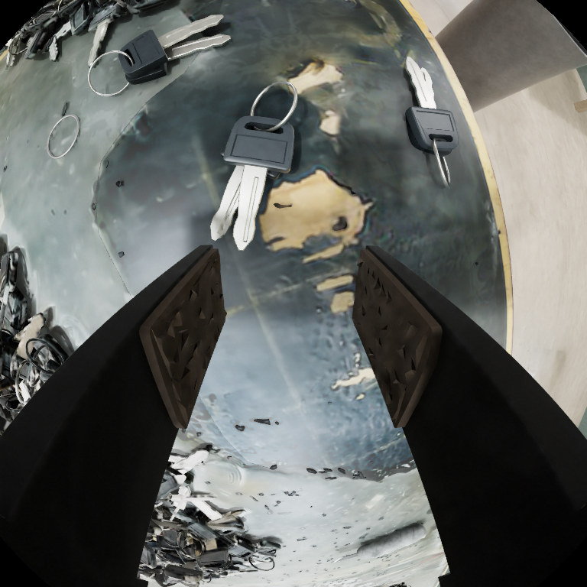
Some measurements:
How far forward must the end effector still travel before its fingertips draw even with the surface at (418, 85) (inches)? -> 1.8
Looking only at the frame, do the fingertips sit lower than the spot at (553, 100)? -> yes
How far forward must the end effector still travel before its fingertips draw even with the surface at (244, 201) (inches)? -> 1.0
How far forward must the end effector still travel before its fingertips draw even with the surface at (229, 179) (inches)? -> 1.3
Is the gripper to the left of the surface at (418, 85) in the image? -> yes
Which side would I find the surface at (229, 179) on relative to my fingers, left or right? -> left
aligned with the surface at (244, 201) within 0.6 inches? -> no
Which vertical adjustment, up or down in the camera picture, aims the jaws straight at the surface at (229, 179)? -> up
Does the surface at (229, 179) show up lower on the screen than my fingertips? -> no
